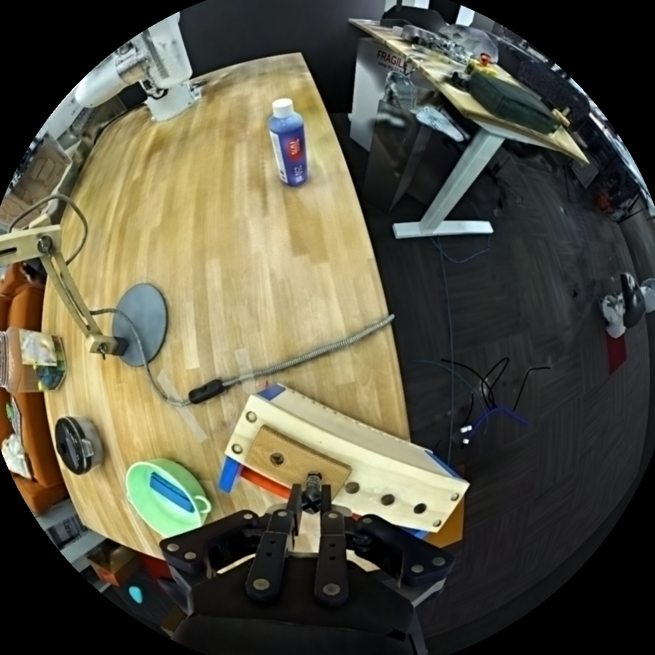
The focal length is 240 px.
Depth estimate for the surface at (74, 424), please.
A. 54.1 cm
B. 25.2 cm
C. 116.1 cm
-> B. 25.2 cm
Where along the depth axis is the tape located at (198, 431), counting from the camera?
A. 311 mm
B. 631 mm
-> A. 311 mm
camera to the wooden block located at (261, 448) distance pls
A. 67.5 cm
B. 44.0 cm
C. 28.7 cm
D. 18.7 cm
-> D. 18.7 cm
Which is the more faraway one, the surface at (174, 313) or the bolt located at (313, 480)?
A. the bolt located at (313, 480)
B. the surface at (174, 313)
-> B. the surface at (174, 313)
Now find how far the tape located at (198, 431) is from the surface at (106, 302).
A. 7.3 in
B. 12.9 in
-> B. 12.9 in
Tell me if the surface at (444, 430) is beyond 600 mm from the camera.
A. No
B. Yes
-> B. Yes
